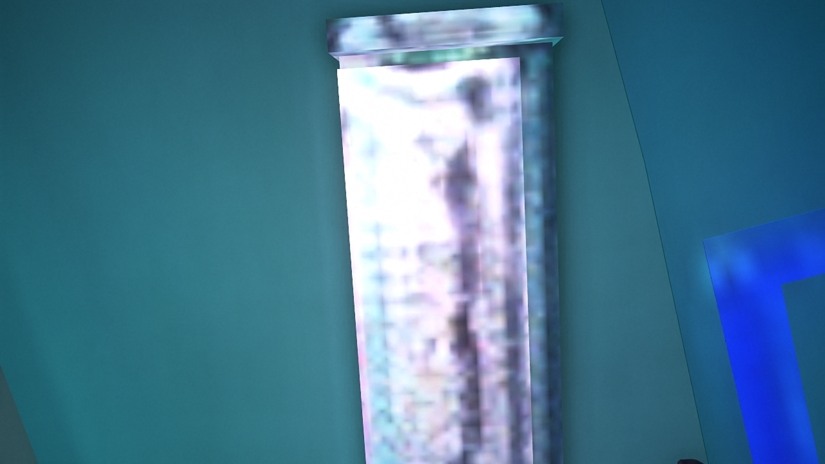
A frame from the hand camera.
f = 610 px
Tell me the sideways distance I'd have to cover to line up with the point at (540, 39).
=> Right: 0.9 cm.
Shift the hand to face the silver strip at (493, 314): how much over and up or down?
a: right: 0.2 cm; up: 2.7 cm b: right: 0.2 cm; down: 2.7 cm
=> a
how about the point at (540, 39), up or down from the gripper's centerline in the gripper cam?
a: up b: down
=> a
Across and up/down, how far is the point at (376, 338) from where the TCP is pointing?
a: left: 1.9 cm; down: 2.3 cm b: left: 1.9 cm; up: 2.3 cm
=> b
